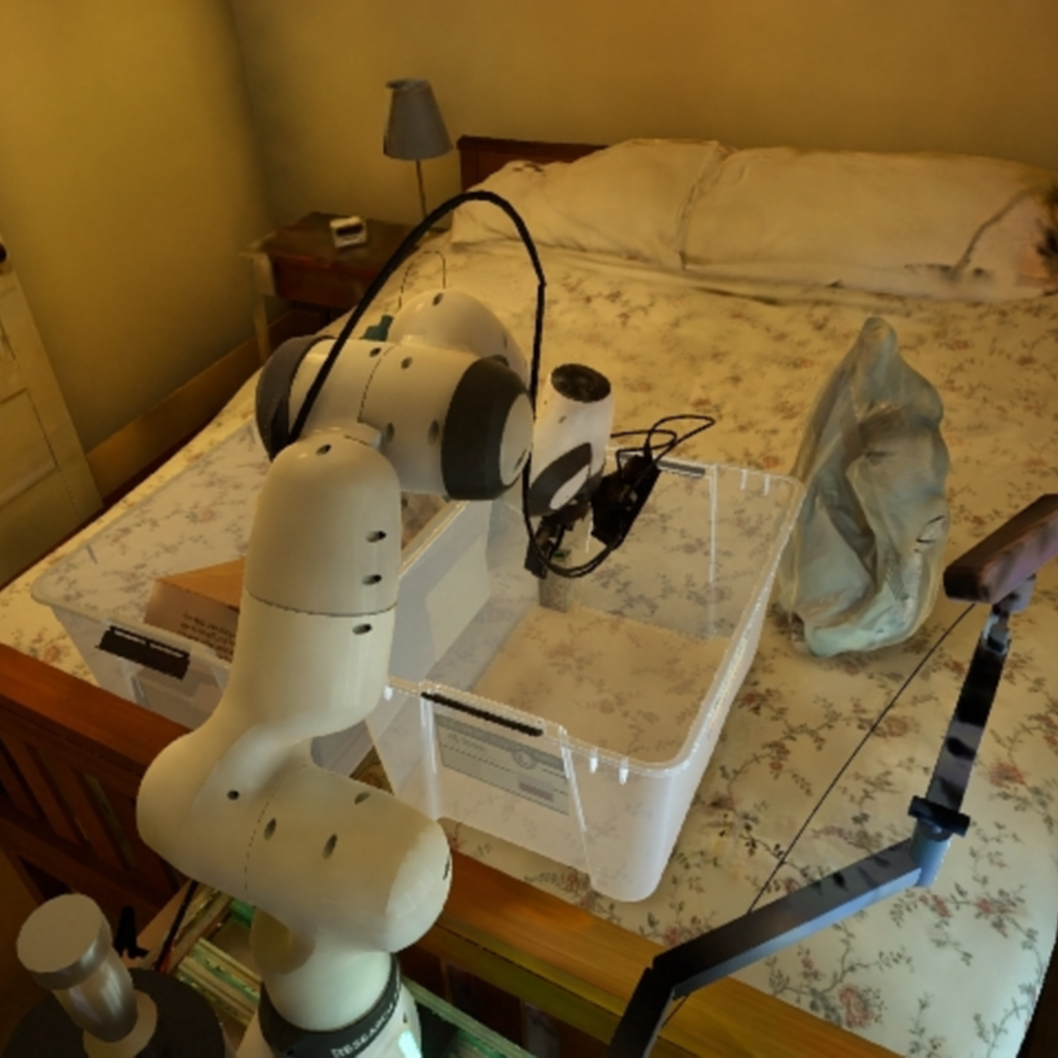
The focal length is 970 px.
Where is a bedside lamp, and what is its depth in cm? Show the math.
Pixel: (408, 133)
Edge pixels: (390, 156), (449, 135)
Span in the image = sqrt((449 - 390)^2 + (156 - 135)^2) = 63 px
True span ≈ 18.4 cm
Distance = focal length * true span / span in the image = 970 * 18.4 / 63 = 283.3 cm
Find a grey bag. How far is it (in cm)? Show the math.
Pixel: (865, 472)
Edge pixels: (851, 649), (890, 324)
Span in the image = sqrt((890 - 851)^2 + (649 - 324)^2) = 327 px
True span ≈ 41.8 cm
Distance = focal length * true span / span in the image = 970 * 41.8 / 327 = 124.0 cm
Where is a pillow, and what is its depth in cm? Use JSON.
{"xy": [926, 236], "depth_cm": 206.6}
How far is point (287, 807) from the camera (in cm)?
68.8
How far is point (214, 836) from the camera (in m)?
0.694
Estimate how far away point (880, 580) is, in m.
1.252
